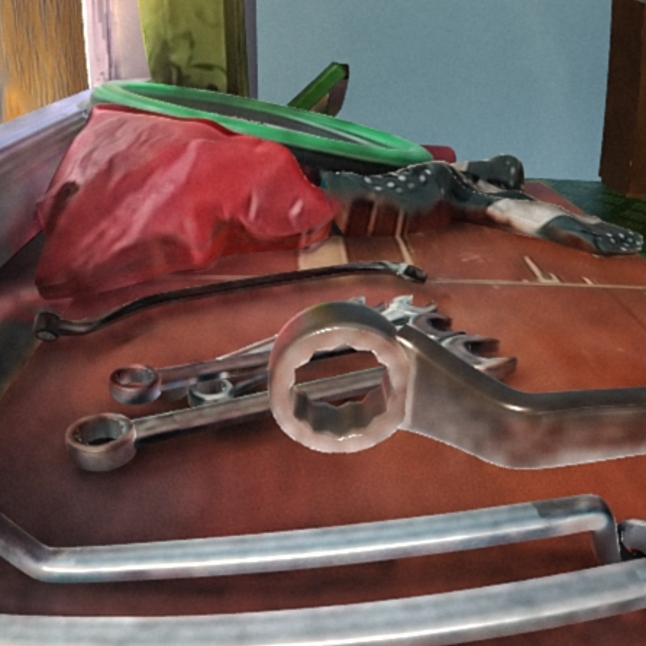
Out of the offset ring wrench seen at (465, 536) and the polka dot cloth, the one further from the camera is the polka dot cloth.
